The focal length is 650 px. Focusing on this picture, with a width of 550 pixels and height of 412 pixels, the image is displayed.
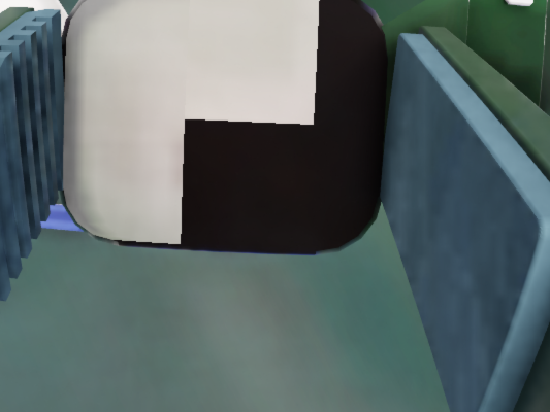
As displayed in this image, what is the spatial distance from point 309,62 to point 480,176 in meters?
0.038

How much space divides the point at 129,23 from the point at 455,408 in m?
0.060

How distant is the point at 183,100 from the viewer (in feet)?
0.270

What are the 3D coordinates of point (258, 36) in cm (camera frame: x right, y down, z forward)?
(-0.2, -2.2, 8.1)

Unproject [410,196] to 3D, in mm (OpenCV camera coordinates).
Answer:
(15, -1, 72)

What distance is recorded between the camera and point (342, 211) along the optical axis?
0.087 meters

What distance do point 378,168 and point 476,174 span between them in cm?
3.5

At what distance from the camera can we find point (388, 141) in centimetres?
8.3

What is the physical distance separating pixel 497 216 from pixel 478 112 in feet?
0.041

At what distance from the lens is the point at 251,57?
81 millimetres

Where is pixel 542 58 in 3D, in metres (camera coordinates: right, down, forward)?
(0.036, -0.019, 0.081)

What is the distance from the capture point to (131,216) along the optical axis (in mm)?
86

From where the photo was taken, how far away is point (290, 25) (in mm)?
81

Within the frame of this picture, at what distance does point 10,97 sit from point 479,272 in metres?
0.047

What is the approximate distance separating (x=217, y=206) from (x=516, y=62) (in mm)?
44

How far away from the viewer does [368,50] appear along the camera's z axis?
3.24 inches

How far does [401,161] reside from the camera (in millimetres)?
76

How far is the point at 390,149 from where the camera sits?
82 mm
